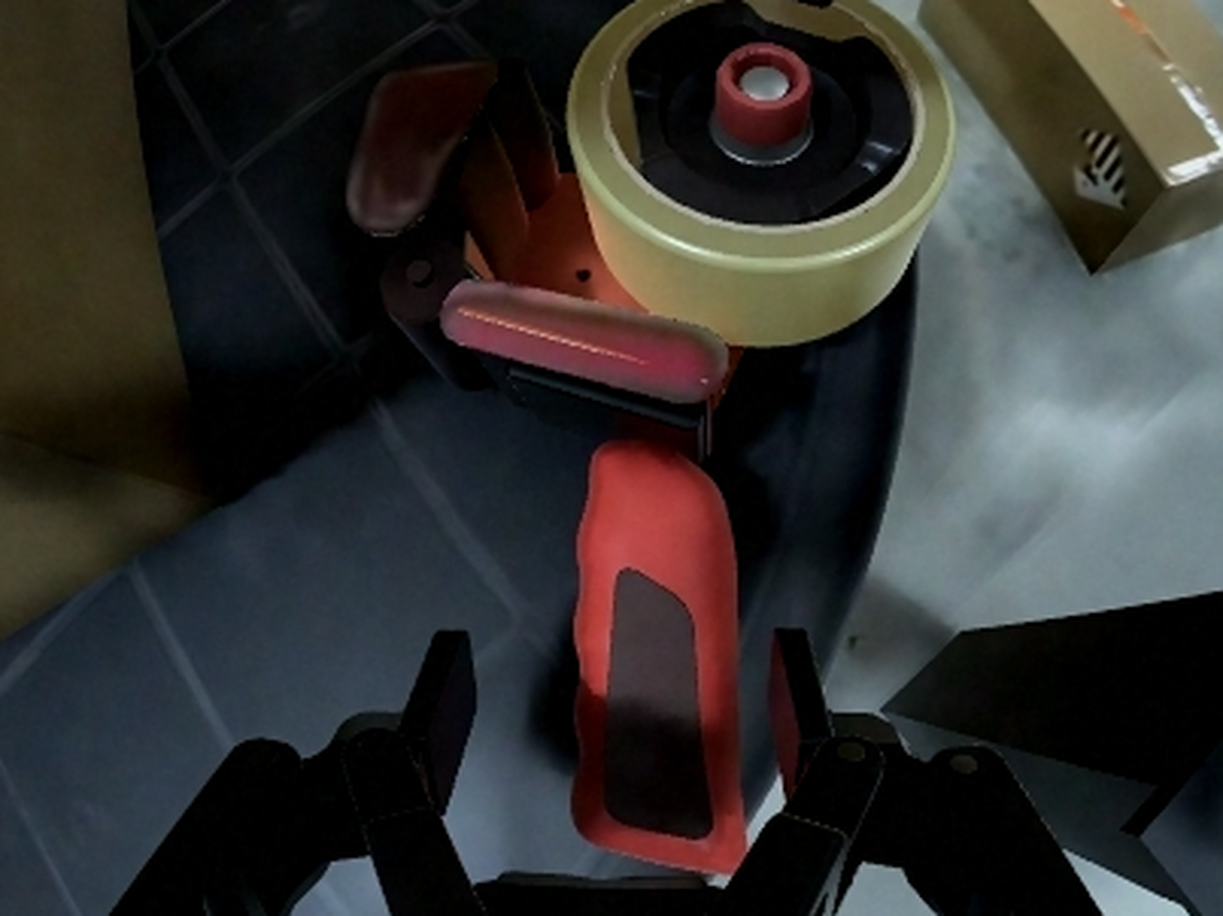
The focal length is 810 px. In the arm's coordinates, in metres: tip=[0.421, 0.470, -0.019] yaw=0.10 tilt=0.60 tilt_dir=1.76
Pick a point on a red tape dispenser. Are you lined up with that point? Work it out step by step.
Red tape dispenser: pixel (672, 547)
Spot straight below the gripper: (629, 651)
Error right in the picture ~ 0.011 m
Error up in the picture ~ 0.022 m
Picture right, in the arm's axes = (cos(yaw), sin(yaw)) = (cos(0.10), sin(0.10)) = (0.995, 0.100)
Picture up, in the arm's axes = (-sin(yaw), cos(yaw)) = (-0.100, 0.995)
Move = error right * picture right + error up * picture up = 0.011 * (0.995, 0.100) + 0.022 * (-0.100, 0.995) = (0.009, 0.023) m
Target = tip + move = (0.421, 0.470) + (0.009, 0.023) = (0.430, 0.493) m
Length of the move = sqrt(0.009**2 + 0.023**2) = 0.025 m
Lined up (within 0.02 m)? 0.025 >= 0.02, so no
